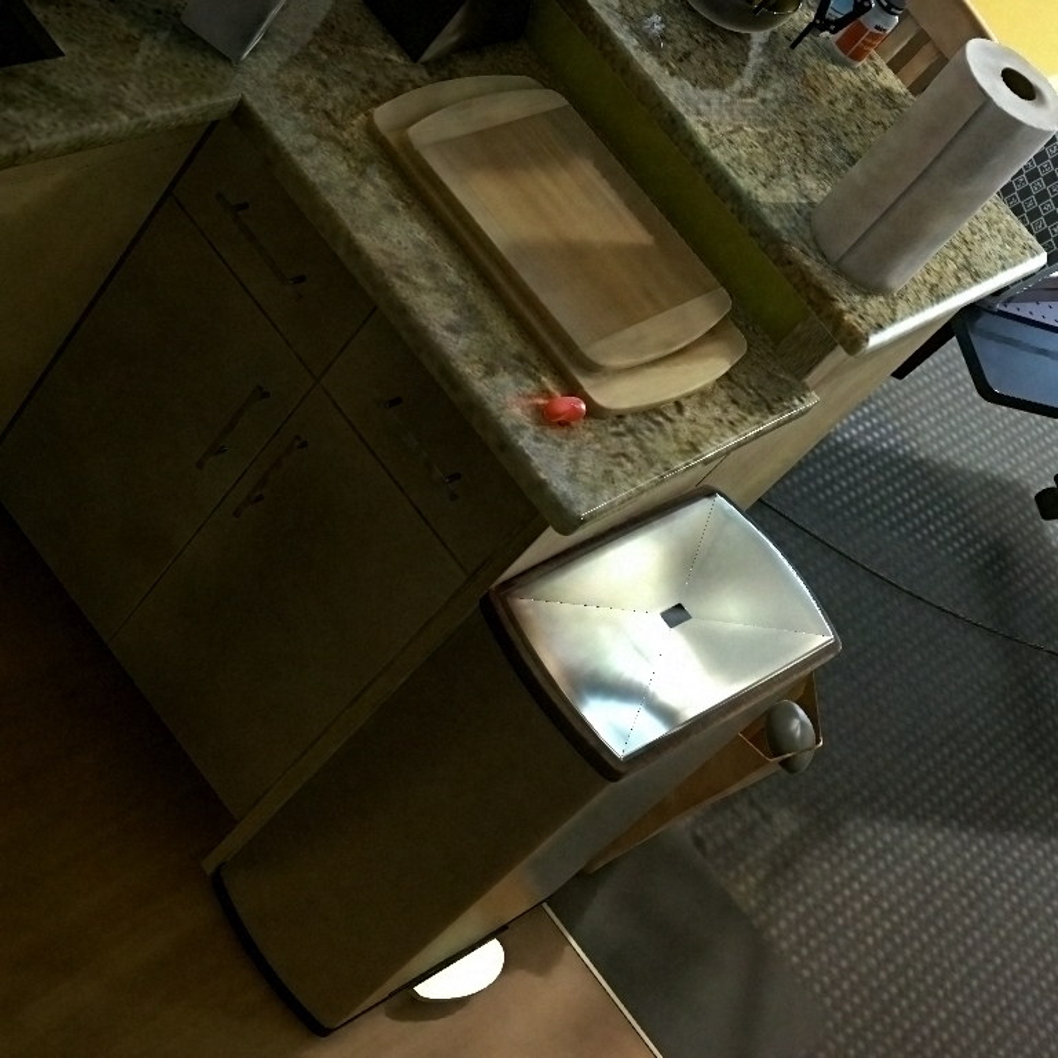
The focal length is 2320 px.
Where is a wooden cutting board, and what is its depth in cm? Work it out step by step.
Pixel: (503, 182)
Edge pixels: (466, 100), (672, 352)
Size in pixels = √((672 - 466)² + (352 - 100)²) = 325 px
Real size ≈ 37.0 cm
Depth = focal length × real size / size in pixels = 2320 × 37.0 / 325 = 264.1 cm
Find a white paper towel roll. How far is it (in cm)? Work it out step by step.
Pixel: (868, 225)
Edge pixels: (841, 272), (1031, 64)
Size in pixels = √((1031 - 841)² + (272 - 64)²) = 282 px
Real size ≈ 31.0 cm
Depth = focal length × real size / size in pixels = 2320 × 31.0 / 282 = 255.0 cm
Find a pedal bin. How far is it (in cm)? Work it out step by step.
Pixel: (411, 806)
Edge pixels: (275, 992), (761, 527)
Size in pixels = √((761 - 275)² + (992 - 527)²) = 673 px
Real size ≈ 82.2 cm
Depth = focal length × real size / size in pixels = 2320 × 82.2 / 673 = 283.4 cm
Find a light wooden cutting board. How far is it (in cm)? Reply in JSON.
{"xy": [598, 397], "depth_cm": 244.9}
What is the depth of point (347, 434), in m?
2.553
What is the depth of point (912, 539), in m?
4.225
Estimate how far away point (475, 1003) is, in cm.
303.7
